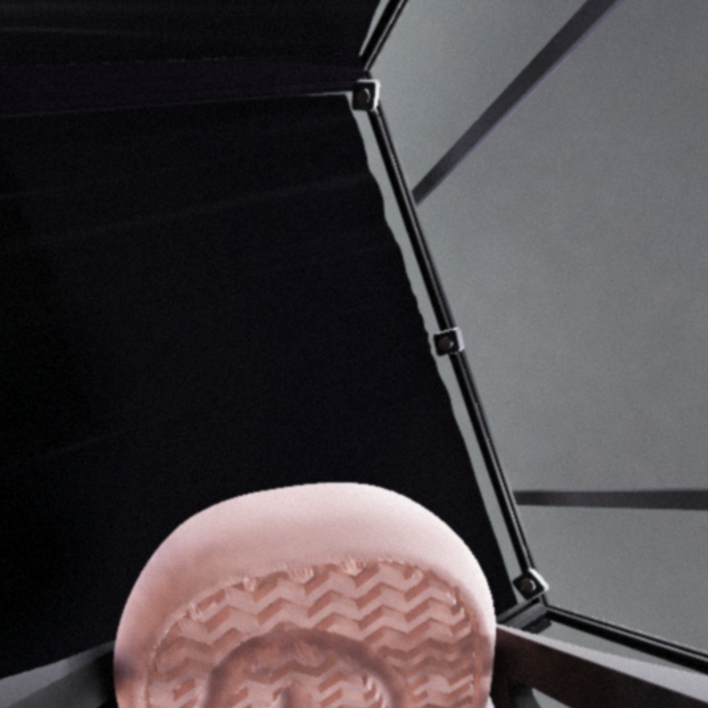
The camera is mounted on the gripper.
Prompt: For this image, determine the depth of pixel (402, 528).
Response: 8.4 cm

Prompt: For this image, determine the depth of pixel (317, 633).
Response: 8.2 cm

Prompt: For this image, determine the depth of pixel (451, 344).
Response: 151.0 cm

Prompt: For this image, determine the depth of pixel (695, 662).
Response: 115.5 cm

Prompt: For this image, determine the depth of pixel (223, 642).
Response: 7.3 cm

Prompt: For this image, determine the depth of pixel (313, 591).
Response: 7.6 cm

